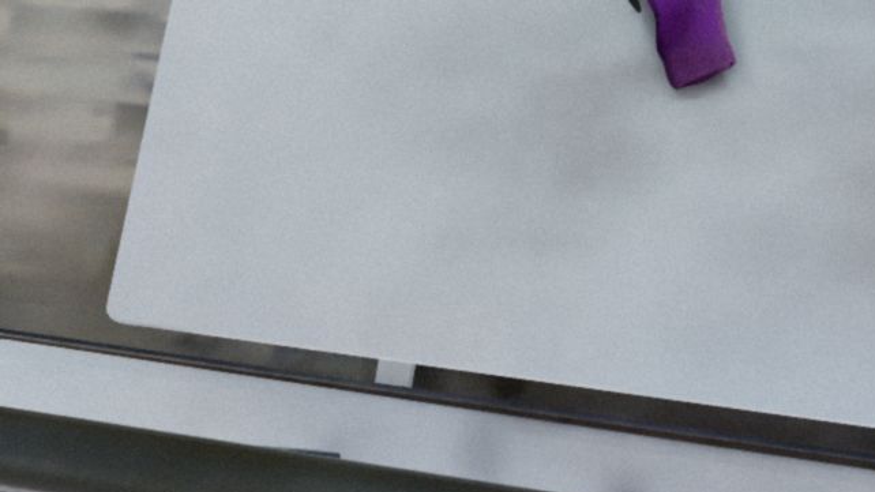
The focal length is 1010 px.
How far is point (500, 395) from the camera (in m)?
1.904
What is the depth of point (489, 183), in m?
1.138
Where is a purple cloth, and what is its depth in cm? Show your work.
Pixel: (693, 30)
Edge pixels: (657, 46), (726, 29)
Size in the image = √((726 − 657)² + (46 − 29)²) = 71 px
True size ≈ 7.7 cm
Depth = focal length × true size / size in the image = 1010 × 7.7 / 71 = 109.5 cm
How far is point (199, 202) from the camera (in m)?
1.197
